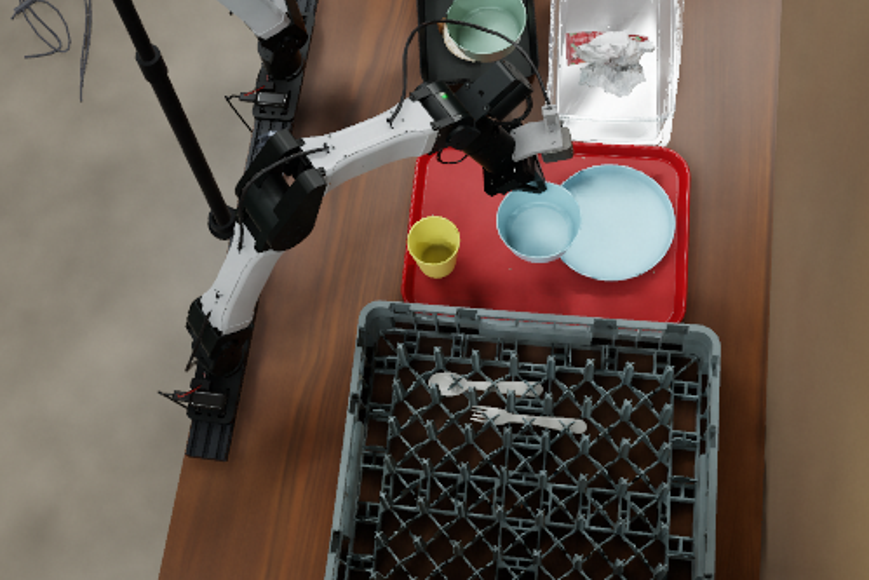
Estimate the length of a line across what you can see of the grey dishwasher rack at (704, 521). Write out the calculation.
Physical size ≈ 50.1 cm
Opposite edges: (343, 440), (717, 450)
Size in the image = √((717 - 343)² + (450 - 440)²) = 374 px
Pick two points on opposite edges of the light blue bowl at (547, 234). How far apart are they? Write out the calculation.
Physical size ≈ 11.7 cm
Opposite edges: (510, 249), (568, 191)
Size in the image = √((568 - 510)² + (249 - 191)²) = 82 px
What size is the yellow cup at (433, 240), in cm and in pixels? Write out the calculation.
Physical size ≈ 9.4 cm
Opposite edges: (433, 216), (433, 278)
Size in the image = 278 - 216 = 62 px
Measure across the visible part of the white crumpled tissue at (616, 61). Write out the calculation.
Physical size ≈ 11.0 cm
Opposite edges: (576, 49), (643, 70)
Size in the image = √((643 - 576)² + (70 - 49)²) = 70 px
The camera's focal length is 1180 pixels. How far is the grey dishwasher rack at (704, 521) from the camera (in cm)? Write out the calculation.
Distance from the camera = focal length · physical size / size in the image = 1180 · 50.1 / 374 = 158.1 cm
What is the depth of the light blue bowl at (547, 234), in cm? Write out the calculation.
Distance from the camera = focal length · physical size / size in the image = 1180 · 11.7 / 82 = 168.4 cm
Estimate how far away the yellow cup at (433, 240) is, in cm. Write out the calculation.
Distance from the camera = focal length · physical size / size in the image = 1180 · 9.4 / 62 = 178.9 cm
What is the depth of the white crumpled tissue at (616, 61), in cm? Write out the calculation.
Distance from the camera = focal length · physical size / size in the image = 1180 · 11.0 / 70 = 185.4 cm
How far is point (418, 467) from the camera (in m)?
1.67
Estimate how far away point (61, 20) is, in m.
2.99
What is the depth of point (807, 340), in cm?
141.9
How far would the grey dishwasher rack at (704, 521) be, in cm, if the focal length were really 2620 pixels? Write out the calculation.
Distance from the camera = focal length · physical size / size in the image = 2620 · 50.1 / 374 = 351.0 cm
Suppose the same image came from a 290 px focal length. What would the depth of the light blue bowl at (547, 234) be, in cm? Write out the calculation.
Distance from the camera = focal length · physical size / size in the image = 290 · 11.7 / 82 = 41.4 cm
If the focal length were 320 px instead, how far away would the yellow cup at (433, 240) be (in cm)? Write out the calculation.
Distance from the camera = focal length · physical size / size in the image = 320 · 9.4 / 62 = 48.5 cm
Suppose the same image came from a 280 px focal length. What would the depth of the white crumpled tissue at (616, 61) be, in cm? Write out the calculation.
Distance from the camera = focal length · physical size / size in the image = 280 · 11.0 / 70 = 44.0 cm
